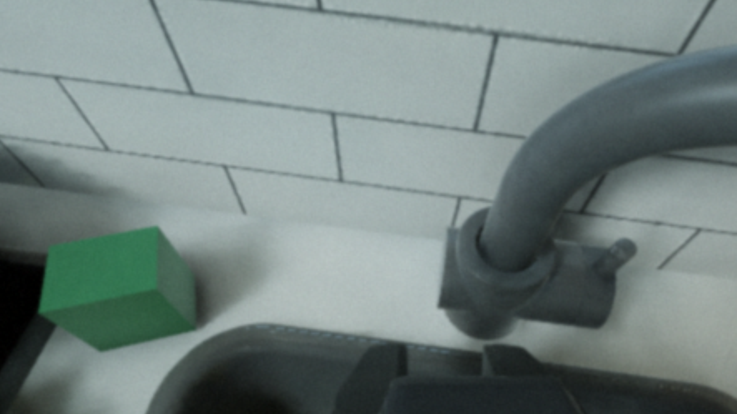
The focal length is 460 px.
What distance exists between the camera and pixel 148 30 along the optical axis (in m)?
0.152

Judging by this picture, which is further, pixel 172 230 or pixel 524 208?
pixel 172 230

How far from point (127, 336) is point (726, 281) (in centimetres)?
25.8

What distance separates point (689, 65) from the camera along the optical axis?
85 mm

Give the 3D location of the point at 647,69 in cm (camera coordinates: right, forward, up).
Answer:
(5.7, 9.2, 2.8)

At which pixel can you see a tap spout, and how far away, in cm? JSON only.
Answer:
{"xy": [626, 118], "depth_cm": 9.2}

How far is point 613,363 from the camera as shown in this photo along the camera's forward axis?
179mm

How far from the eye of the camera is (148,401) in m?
0.180

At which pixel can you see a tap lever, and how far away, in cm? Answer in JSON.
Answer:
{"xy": [596, 295], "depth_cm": 15.6}

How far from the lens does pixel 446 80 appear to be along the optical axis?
0.143 metres

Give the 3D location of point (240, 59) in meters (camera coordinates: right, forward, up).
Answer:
(-0.039, 0.153, 0.046)

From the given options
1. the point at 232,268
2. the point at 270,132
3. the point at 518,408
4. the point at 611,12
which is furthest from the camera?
the point at 232,268

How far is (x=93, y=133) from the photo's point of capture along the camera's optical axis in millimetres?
199

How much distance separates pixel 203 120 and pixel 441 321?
122 mm

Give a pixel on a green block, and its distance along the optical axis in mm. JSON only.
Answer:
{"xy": [158, 288], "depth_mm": 166}

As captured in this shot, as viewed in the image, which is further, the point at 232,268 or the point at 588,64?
the point at 232,268

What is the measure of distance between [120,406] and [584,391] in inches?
6.96

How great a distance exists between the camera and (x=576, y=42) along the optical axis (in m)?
0.124

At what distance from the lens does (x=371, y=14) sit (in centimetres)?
13.1

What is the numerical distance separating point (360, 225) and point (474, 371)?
3.29 inches
